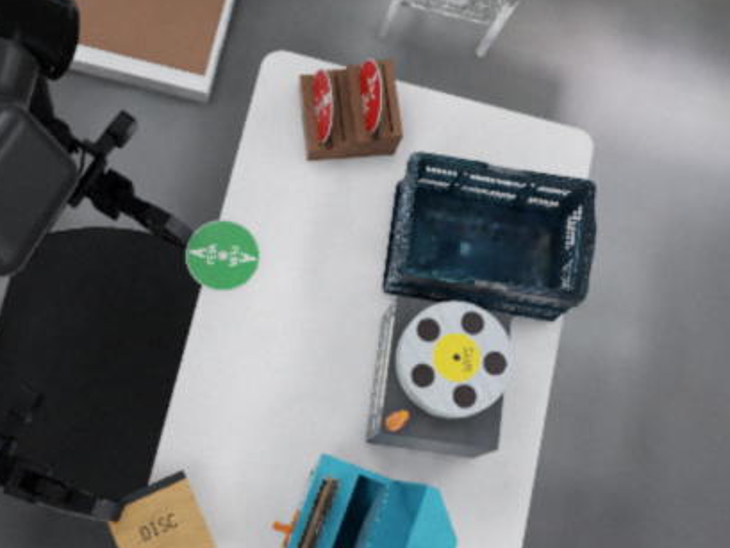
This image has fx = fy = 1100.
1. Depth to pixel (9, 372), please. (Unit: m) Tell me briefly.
Roughly 2.14 m from the viewpoint.
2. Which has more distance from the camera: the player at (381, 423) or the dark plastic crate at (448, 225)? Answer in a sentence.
The dark plastic crate is the more distant one.
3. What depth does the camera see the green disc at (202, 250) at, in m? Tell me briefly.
1.81 m or so.
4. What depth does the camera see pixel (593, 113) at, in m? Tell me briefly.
2.80 m.
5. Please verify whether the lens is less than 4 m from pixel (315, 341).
yes
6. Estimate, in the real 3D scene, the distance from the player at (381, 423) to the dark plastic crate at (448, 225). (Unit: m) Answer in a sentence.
It comes to 0.41 m.
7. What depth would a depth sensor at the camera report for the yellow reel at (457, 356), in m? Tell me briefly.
1.62 m or so.
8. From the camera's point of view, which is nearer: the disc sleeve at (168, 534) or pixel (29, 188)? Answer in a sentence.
Pretty sure it's pixel (29, 188).
